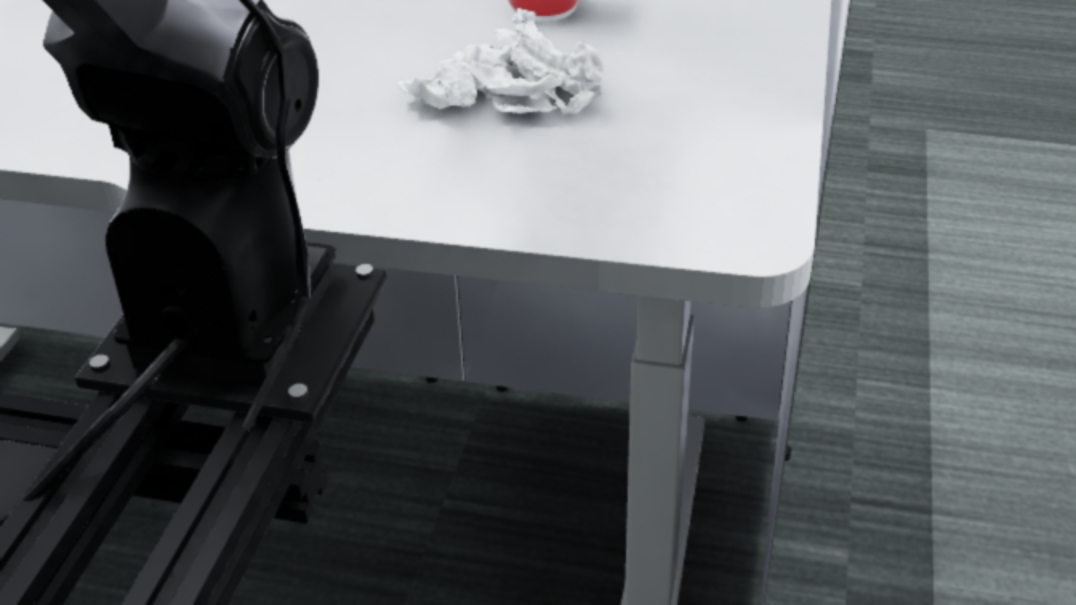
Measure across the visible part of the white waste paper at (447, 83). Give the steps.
True span ≈ 5.2 cm
Edges: (398, 86), (475, 82)
Apparent span = √((475 − 398)² + (86 − 82)²) = 77 px
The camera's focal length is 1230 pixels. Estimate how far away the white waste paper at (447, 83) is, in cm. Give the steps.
Distance from the camera = focal length × true span ÷ apparent span = 1230 × 5.2 ÷ 77 = 83.1 cm
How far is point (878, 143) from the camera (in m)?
2.175
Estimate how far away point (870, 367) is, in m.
1.730
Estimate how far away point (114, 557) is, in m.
1.462
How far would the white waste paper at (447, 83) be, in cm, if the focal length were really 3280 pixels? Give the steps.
Distance from the camera = focal length × true span ÷ apparent span = 3280 × 5.2 ÷ 77 = 221.5 cm
